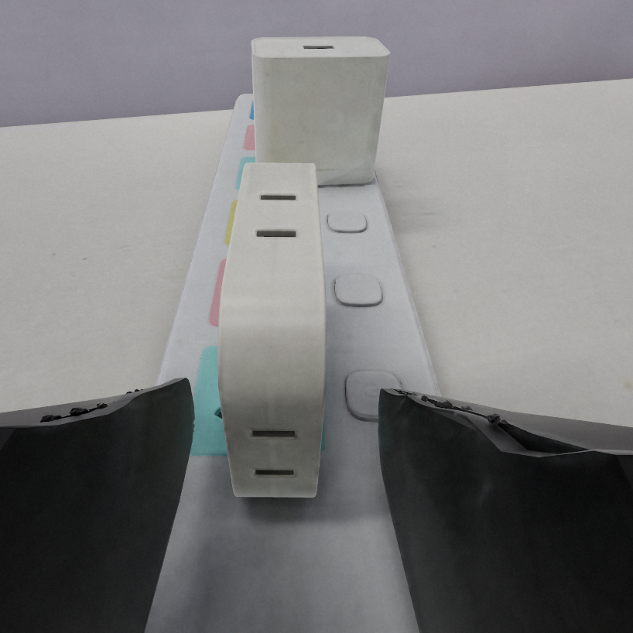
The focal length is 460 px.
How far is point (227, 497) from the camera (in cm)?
10.2
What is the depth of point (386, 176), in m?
0.285
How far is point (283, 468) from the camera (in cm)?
8.3
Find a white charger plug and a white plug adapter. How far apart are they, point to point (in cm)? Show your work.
White charger plug: pixel (296, 82), depth ≈ 18.1 cm
White plug adapter: pixel (272, 459), depth ≈ 8.1 cm
Offset in the image plane ≈ 10.5 cm
Depth offset = 18.1 - 8.1 = 10.0 cm
Distance = √(offset in the image plane² + depth offset²) = √(10.5² + 10.0²) = 14.5 cm
